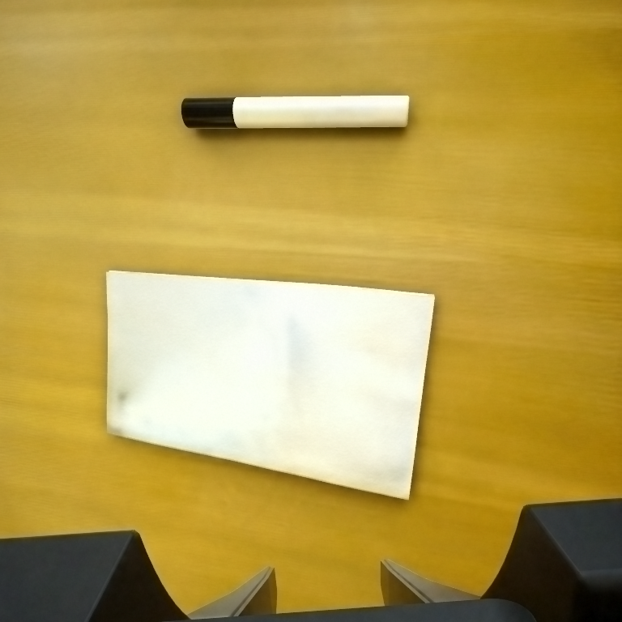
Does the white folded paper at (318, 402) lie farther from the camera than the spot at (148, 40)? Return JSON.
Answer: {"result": false}
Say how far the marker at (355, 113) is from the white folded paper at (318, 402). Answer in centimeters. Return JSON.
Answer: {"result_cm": 17.2}
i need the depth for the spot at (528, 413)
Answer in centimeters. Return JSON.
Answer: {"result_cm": 23.6}
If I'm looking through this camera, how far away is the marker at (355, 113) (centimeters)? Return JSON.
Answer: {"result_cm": 25.1}
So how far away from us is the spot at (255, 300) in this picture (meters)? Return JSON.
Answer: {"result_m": 0.263}
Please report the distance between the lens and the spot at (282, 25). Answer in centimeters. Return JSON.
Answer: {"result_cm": 28.3}
